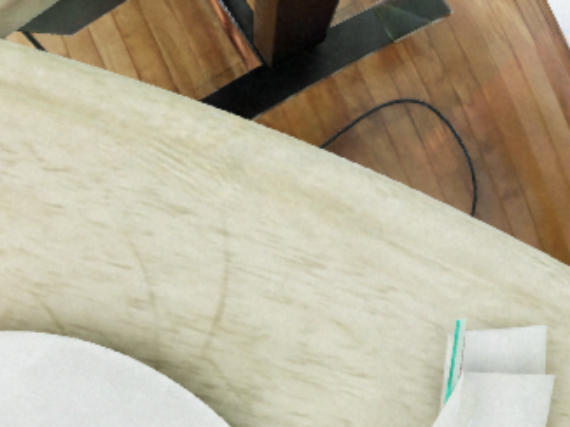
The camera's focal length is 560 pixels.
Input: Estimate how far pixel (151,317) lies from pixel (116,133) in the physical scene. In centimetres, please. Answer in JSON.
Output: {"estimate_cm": 5.8}
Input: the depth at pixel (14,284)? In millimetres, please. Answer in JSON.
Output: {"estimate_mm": 165}
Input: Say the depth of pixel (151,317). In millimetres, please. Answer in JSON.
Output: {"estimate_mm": 167}
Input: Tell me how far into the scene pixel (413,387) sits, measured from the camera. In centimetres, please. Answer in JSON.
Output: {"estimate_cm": 16.9}
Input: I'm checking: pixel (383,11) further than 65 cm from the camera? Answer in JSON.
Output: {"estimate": true}
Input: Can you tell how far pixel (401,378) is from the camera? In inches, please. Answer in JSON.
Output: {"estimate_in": 6.7}
